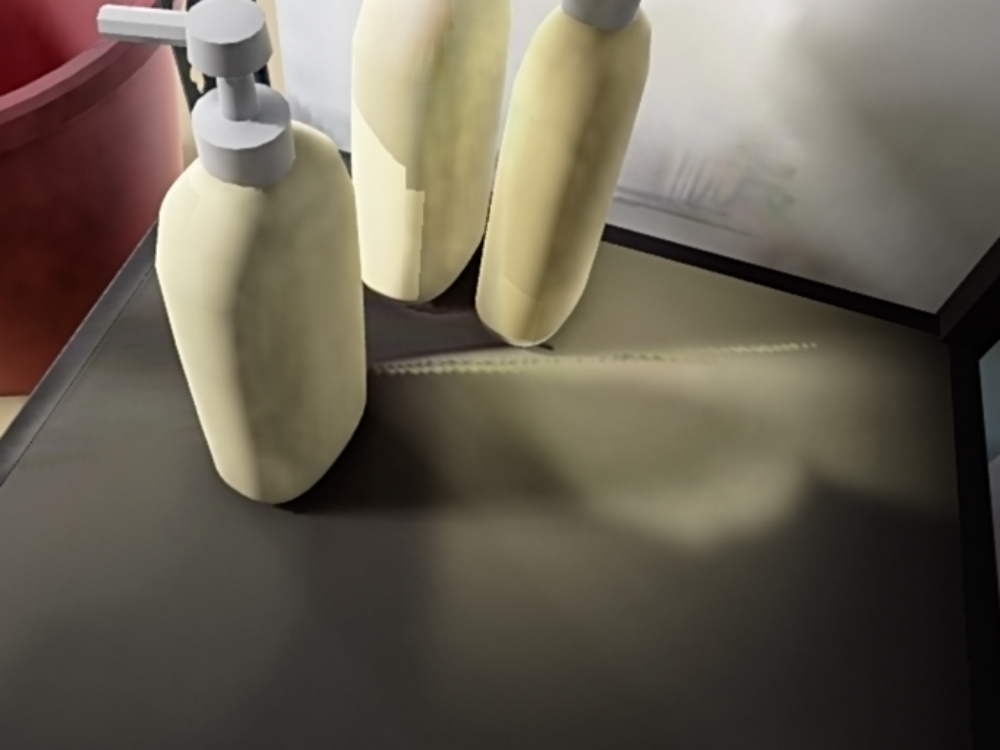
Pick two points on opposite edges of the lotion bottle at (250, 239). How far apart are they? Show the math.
Physical span ~ 5.9 cm
Edge pixels: (156, 262), (357, 214)
Span in pixels = sqrt((357 - 156)**2 + (262 - 214)**2) = 207 px
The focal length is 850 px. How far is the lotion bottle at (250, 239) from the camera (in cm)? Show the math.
Distance from the camera = focal length * physical span / span in pixels = 850 * 5.9 / 207 = 24.2 cm
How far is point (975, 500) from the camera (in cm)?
35.4
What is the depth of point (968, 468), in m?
0.363
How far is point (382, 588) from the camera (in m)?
0.320
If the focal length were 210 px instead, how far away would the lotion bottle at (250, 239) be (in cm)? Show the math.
Distance from the camera = focal length * physical span / span in pixels = 210 * 5.9 / 207 = 6.0 cm
